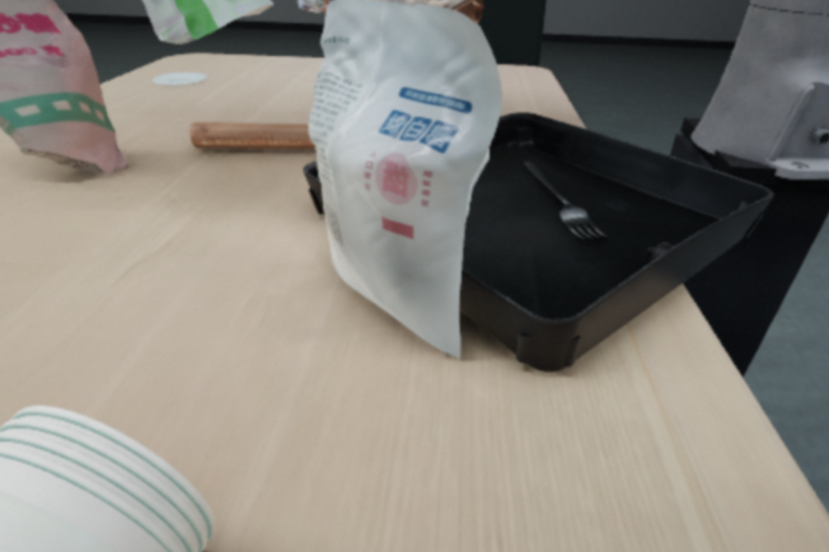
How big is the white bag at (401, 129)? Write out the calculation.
Real size ≈ 15.9 cm
Edges: (372, 302), (423, 3)
Size in the image = sqrt((423 - 372)^2 + (302 - 3)^2) = 303 px
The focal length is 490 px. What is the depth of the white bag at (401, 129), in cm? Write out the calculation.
Depth = focal length * real size / size in the image = 490 * 15.9 / 303 = 25.7 cm
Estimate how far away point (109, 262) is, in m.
0.346
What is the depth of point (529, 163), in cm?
50.8
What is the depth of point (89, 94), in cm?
44.5
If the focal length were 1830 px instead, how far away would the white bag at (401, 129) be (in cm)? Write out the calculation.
Depth = focal length * real size / size in the image = 1830 * 15.9 / 303 = 96.0 cm
